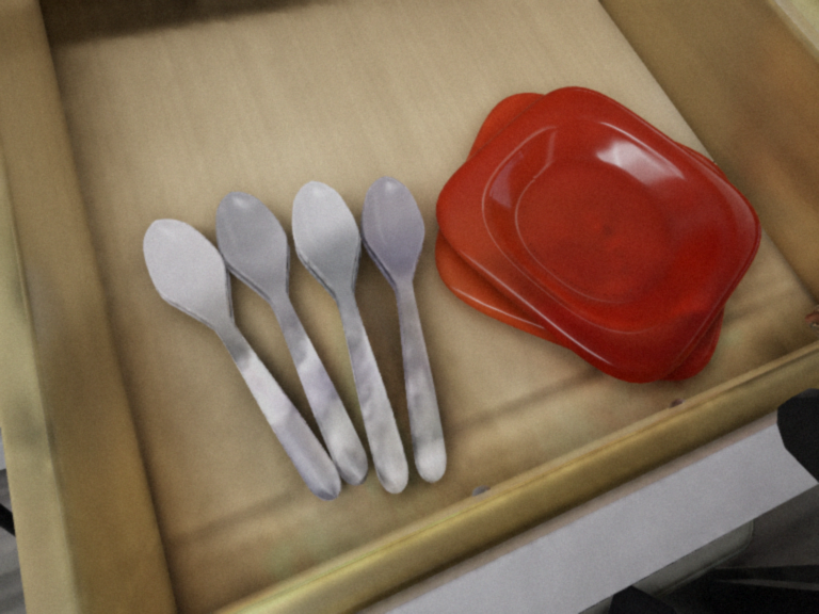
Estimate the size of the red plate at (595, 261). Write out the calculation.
Physical span: about 14.8 cm
Edge pixels: (491, 138), (715, 318)
Apparent span = sqrt((715 - 491)^2 + (318 - 138)^2) = 287 px
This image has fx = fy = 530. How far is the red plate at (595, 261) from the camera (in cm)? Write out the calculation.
Distance = focal length * physical span / apparent span = 530 * 14.8 / 287 = 27.3 cm
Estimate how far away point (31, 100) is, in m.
0.240
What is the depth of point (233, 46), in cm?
32.3
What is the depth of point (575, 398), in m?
0.261
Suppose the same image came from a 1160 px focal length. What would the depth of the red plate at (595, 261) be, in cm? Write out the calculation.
Distance = focal length * physical span / apparent span = 1160 * 14.8 / 287 = 59.8 cm
